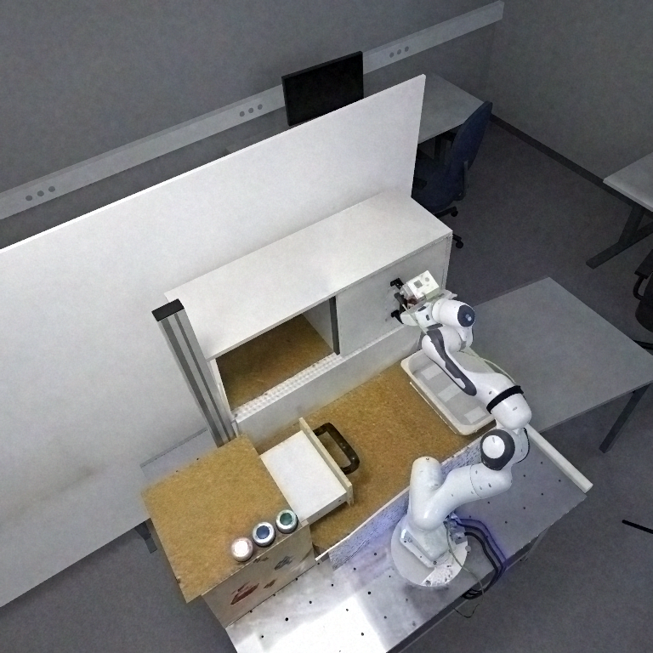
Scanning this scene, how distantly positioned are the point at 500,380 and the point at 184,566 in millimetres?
1145

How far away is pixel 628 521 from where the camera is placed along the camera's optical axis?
2.91m

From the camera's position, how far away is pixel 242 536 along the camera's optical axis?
182.5 cm

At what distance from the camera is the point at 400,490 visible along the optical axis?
2108 millimetres

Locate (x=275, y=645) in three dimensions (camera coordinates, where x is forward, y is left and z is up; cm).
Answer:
(199.5, 18.0, -111.6)

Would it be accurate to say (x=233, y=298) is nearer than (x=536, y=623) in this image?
Yes

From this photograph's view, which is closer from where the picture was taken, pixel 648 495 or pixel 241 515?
pixel 241 515

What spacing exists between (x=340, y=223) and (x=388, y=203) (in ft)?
0.70

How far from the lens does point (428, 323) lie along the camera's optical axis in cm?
197.4

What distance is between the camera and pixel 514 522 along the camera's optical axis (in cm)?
220.3

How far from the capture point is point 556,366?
2.64 meters

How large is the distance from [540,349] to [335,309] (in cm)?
120.8

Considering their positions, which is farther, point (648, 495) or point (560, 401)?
point (648, 495)

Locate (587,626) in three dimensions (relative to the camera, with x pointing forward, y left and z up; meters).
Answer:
(2.672, -1.225, -1.404)

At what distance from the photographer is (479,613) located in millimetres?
2739

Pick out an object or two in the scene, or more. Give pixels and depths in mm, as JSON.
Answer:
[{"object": "drawer", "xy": [305, 486], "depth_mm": 2033}, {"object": "white-topped light button", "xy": [235, 549], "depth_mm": 1763}]

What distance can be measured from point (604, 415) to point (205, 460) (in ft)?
8.07

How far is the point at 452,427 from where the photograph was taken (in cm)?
222.2
